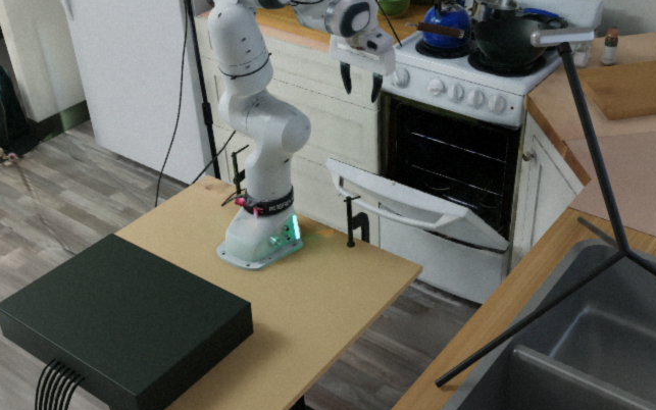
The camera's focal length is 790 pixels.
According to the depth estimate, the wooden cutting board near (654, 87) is 2.25 metres from the camera.
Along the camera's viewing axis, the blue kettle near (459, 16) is 2.48 metres out.
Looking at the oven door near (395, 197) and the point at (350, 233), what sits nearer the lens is the point at (350, 233).
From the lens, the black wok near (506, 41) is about 2.50 metres away.
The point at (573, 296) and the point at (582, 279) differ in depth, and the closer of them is the point at (582, 279).
